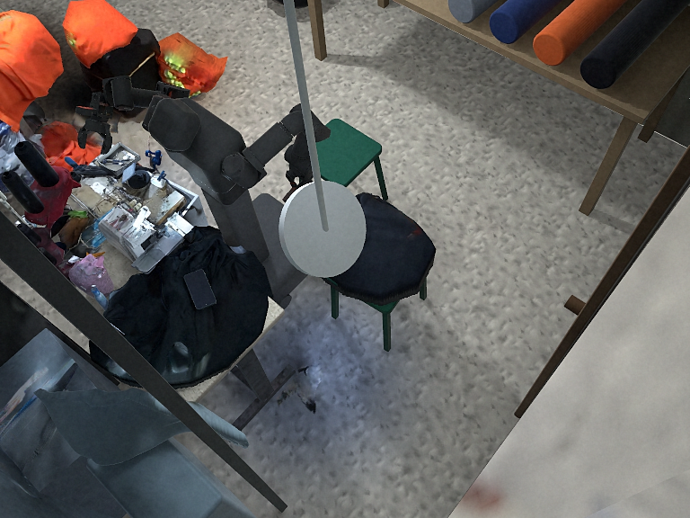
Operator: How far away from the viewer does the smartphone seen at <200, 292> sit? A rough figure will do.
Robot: About 7 ft from the camera.
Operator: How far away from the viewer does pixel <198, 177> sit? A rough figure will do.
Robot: About 8 ft from the camera.
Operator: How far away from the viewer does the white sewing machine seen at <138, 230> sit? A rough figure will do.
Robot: About 7 ft from the camera.
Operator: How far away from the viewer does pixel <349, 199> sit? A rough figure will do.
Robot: About 5 ft from the camera.
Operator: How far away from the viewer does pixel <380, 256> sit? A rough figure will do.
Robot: About 9 ft from the camera.
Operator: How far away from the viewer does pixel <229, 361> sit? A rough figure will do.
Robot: About 7 ft from the camera.
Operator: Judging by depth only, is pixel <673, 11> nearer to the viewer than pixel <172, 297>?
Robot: Nope.
